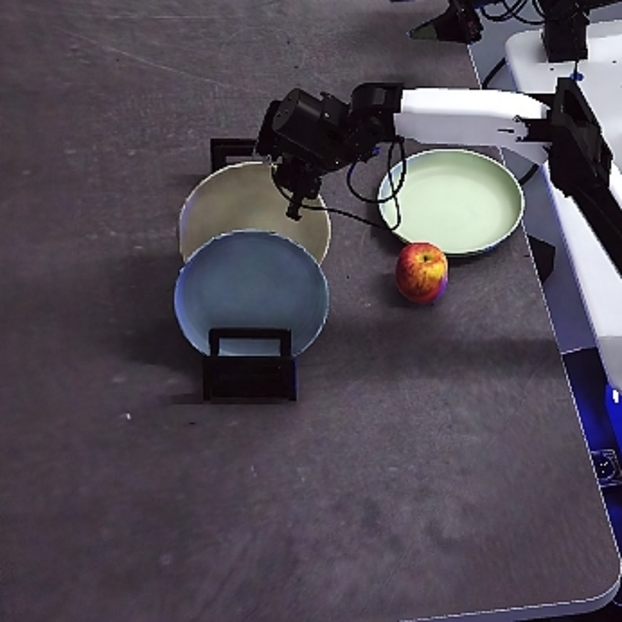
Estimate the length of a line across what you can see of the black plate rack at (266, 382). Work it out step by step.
Actual size ≈ 11.9 cm
Edges: (201, 364), (296, 364)
Size in pixels = 296 − 201 = 95 px
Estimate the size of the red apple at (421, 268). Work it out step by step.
Actual size ≈ 7.9 cm
Edges: (421, 243), (421, 303)
Size in pixels = 303 − 243 = 60 px
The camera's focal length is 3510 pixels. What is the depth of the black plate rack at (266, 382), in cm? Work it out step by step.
Distance from the camera = focal length × actual size / size in pixels = 3510 × 11.9 / 95 = 439.7 cm
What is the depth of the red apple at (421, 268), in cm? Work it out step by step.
Distance from the camera = focal length × actual size / size in pixels = 3510 × 7.9 / 60 = 462.1 cm
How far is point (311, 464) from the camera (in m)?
4.384
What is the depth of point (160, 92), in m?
4.838
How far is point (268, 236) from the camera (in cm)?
442.2
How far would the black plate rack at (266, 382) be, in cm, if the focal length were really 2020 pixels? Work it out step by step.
Distance from the camera = focal length × actual size / size in pixels = 2020 × 11.9 / 95 = 253.0 cm
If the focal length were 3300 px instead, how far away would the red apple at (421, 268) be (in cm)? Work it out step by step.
Distance from the camera = focal length × actual size / size in pixels = 3300 × 7.9 / 60 = 434.5 cm
